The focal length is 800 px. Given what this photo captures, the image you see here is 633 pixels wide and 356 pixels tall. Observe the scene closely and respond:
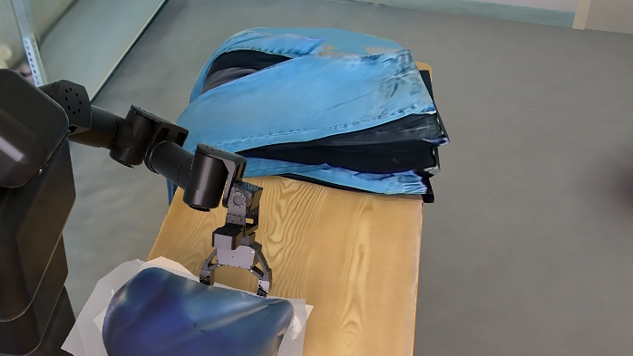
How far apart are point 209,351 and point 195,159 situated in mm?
380

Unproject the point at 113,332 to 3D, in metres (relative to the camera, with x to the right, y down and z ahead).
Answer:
(-0.376, 0.288, 1.488)

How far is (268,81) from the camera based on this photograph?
2.07m

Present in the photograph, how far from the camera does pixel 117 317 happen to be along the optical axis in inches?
59.29

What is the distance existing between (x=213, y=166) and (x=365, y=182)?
46.0 cm

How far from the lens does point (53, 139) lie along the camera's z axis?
1.23 meters

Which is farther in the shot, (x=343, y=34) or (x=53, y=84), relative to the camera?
(x=343, y=34)

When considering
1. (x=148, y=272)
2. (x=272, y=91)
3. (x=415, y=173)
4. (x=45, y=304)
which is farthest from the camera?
(x=272, y=91)

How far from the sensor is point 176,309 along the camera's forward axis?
5.008 feet

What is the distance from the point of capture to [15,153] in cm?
117.8

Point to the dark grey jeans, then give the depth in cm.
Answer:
(385, 140), 190.3 cm

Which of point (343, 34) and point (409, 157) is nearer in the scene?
point (409, 157)

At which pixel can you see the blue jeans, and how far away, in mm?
[298,169], 1951 mm

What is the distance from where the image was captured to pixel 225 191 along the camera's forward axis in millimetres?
1587

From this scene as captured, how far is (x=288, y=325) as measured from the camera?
156.1cm

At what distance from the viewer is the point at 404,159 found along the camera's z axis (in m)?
1.91

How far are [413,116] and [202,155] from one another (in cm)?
57.0

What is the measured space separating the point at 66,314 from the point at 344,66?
929 millimetres

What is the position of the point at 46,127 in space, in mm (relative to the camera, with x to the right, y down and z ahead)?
(-414, -78, 1218)

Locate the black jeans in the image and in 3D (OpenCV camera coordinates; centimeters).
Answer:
[402, 168], at (20.4, -2.4, 190.0)
